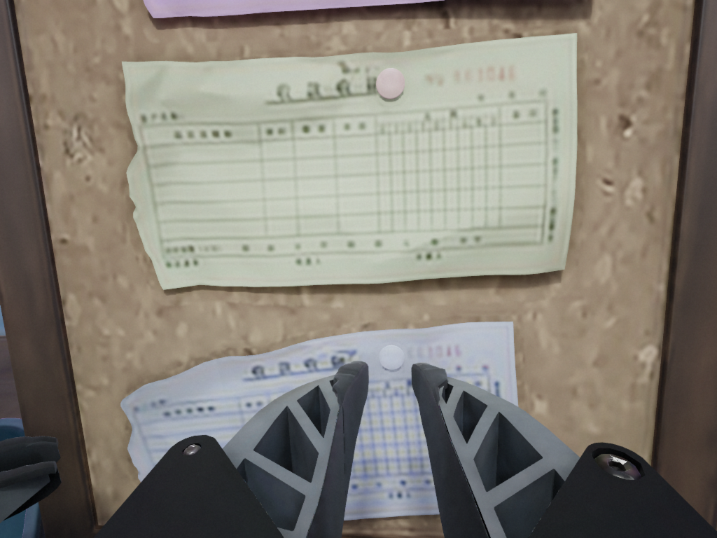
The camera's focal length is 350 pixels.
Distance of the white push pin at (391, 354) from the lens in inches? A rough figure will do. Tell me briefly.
It's about 6 inches away.
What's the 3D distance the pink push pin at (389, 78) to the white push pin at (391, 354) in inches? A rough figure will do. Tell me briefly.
They're about 4 inches apart.
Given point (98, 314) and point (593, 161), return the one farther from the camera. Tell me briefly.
Point (98, 314) is deeper.
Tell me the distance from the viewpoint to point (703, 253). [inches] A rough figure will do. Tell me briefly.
5 inches, roughly.
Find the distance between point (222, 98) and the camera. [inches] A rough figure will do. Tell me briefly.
It's roughly 5 inches from the lens.
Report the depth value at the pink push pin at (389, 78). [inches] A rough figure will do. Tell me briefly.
Estimated at 5 inches.
